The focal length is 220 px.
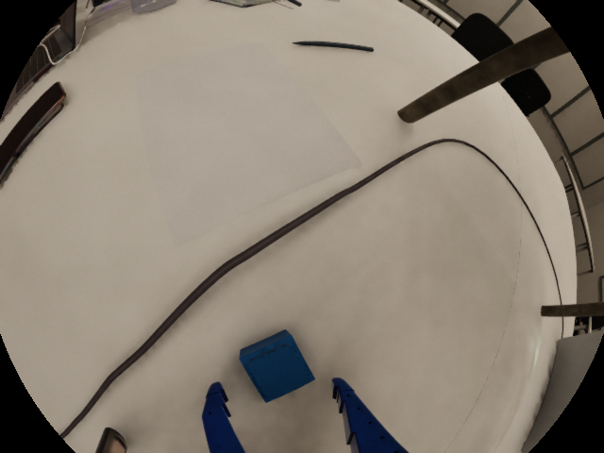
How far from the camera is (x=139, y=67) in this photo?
6.19 inches

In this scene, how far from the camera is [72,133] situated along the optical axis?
11.9 centimetres

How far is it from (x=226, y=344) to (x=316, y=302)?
6.3cm

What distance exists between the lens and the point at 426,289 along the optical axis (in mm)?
160

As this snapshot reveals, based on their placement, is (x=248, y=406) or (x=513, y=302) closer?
(x=248, y=406)

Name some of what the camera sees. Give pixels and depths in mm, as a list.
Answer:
- blue block [276,365]: 98 mm
- pen [361,48]: 249 mm
- black cable [144,346]: 92 mm

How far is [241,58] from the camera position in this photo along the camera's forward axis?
189 mm

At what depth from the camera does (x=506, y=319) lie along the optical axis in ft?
0.591

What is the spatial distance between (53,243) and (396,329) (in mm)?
283

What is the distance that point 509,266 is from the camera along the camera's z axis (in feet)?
0.674

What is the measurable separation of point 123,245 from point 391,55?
0.445 m

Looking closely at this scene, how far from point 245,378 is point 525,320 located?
0.395 m

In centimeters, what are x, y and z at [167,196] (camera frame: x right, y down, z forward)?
(-9.3, -2.0, 13.2)

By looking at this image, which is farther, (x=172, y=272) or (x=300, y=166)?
(x=300, y=166)

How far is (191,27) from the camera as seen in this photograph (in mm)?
195

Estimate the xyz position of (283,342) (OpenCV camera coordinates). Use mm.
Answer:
(-10, 62, 107)

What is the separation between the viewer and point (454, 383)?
0.141 m

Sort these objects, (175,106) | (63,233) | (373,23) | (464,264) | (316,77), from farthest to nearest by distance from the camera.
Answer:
(373,23)
(316,77)
(464,264)
(175,106)
(63,233)
